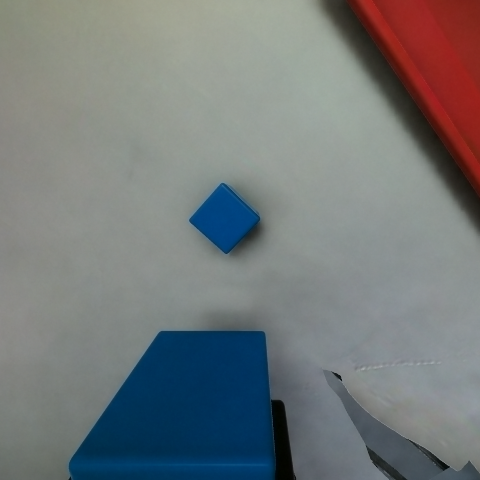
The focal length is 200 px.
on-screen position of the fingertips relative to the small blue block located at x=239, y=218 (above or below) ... below
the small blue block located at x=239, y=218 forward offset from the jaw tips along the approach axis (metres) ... 0.047
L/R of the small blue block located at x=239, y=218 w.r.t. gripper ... right
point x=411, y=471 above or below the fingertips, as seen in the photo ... below
